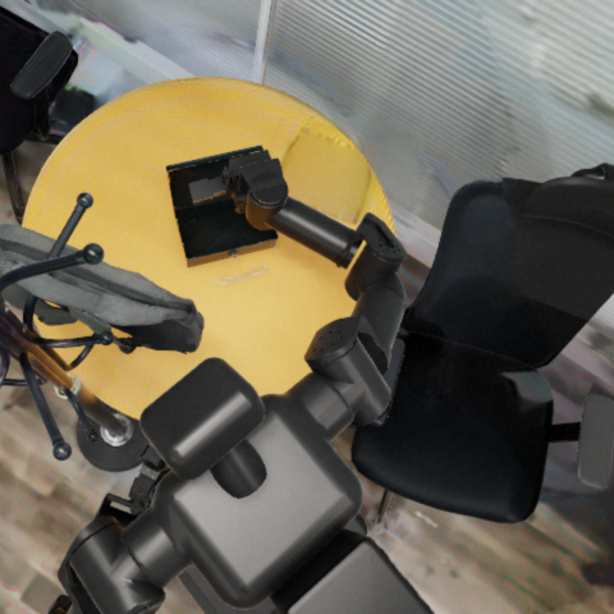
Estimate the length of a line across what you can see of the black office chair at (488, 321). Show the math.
Physical size ≈ 92.7 cm
Edges: (474, 517), (499, 177)
Size in pixels = sqrt((499 - 474)^2 + (517 - 177)^2) = 341 px
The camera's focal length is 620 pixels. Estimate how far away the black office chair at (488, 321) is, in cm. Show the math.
Distance from the camera = focal length * physical size / size in pixels = 620 * 92.7 / 341 = 168.5 cm
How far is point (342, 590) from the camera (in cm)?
75.1
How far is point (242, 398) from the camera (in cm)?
78.7
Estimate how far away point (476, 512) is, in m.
1.724
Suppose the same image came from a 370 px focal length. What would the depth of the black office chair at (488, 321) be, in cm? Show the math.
Distance from the camera = focal length * physical size / size in pixels = 370 * 92.7 / 341 = 100.6 cm
